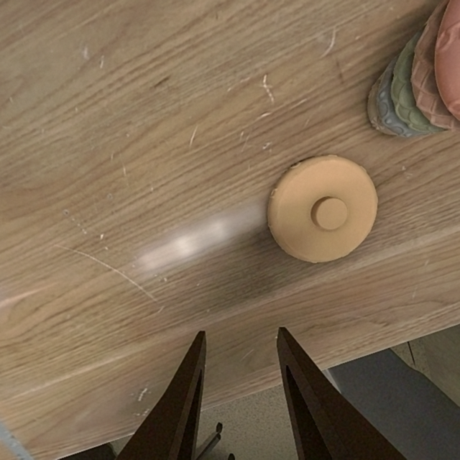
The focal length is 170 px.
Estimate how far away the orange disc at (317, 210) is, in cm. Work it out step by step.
Real size ~ 9.1 cm
Opposite edges: (269, 228), (375, 189)
Apparent size = sqrt((375 - 269)**2 + (228 - 189)**2) = 113 px
Depth = focal length * real size / apparent size = 170 * 9.1 / 113 = 13.7 cm
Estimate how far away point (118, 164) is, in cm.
15.0
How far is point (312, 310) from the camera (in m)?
0.181
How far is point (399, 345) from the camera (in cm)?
122.6
